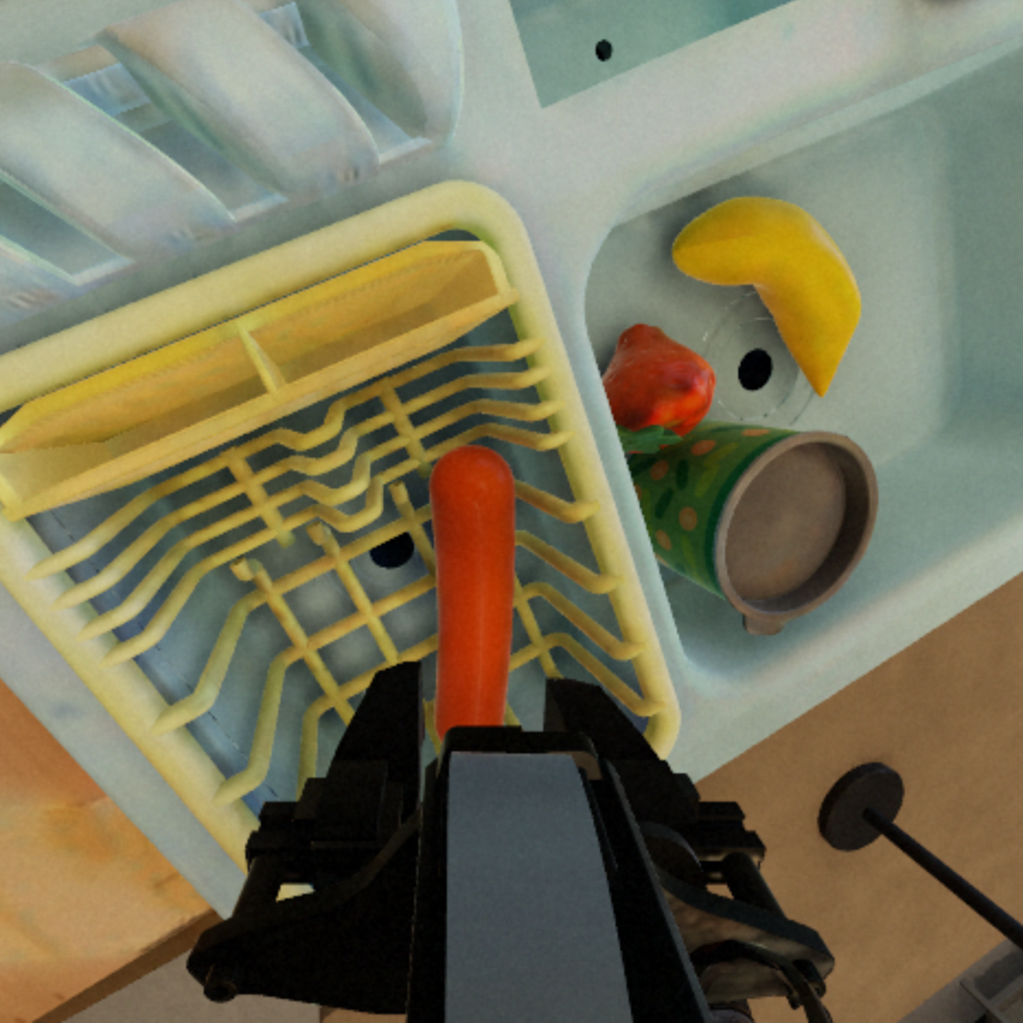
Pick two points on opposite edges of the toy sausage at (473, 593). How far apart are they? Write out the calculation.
Actual span ≈ 2.5 cm
Endpoints: (436, 593), (514, 593)
Apparent span = 514 - 436 = 78 px
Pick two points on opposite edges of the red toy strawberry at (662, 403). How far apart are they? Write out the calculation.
Actual span ≈ 3.6 cm
Endpoints: (609, 367), (696, 427)
Apparent span = √((696 - 609)² + (427 - 367)²) = 106 px
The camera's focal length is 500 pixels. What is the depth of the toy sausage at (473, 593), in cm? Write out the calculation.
Distance = focal length × actual span / apparent span = 500 × 2.5 / 78 = 16.0 cm
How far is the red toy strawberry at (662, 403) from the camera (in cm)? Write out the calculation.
Distance = focal length × actual span / apparent span = 500 × 3.6 / 106 = 17.0 cm
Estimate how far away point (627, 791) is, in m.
0.096
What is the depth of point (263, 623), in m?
0.177
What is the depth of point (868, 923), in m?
0.445
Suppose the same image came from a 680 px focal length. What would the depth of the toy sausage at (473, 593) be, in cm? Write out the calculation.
Distance = focal length × actual span / apparent span = 680 × 2.5 / 78 = 21.8 cm
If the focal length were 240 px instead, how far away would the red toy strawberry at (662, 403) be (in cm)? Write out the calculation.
Distance = focal length × actual span / apparent span = 240 × 3.6 / 106 = 8.2 cm
